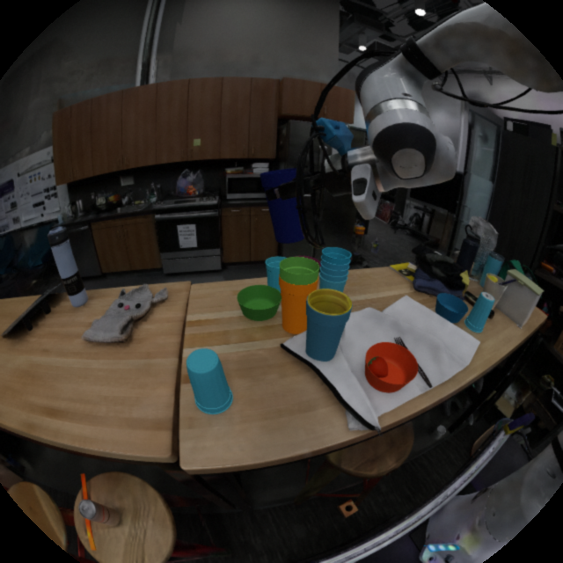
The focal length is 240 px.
> What's the spatial distance between the red orange bowl near (396, 363) and the blue bowl near (456, 306)?
A. 39.2 cm
B. 75.8 cm
A
> Determine the physical width of the green bowl near (267, 299).
A. 3.2 cm
B. 6.0 cm
C. 11.4 cm
C
> Which is farther away in this picture, the blue bowl near (456, 306) or the stool near (371, 464)?
A. the stool
B. the blue bowl
B
